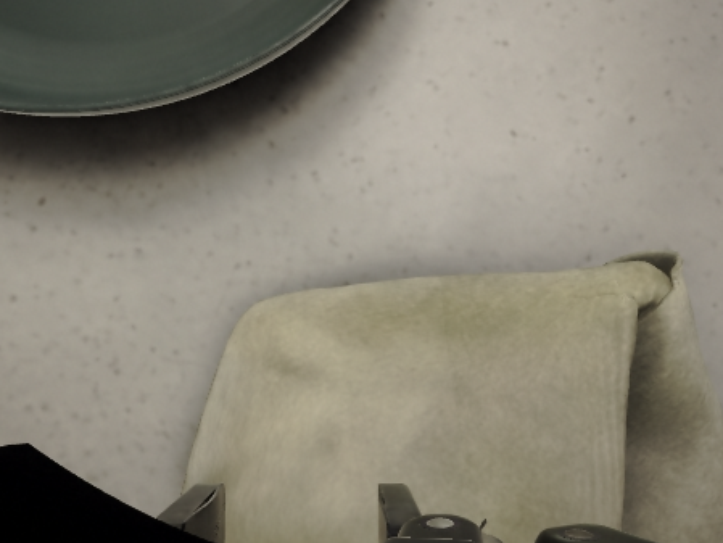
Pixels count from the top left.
> I'd like the distance from the camera to point 604,74.
about 23.9 cm
> Does the camera see point 487,194 from a shorter distance than point 197,492?
no
> How far is point 718,86 from where the picture was taken?
about 24.0 cm
> What distance separates point 293,360 from the camera?
about 21.2 cm
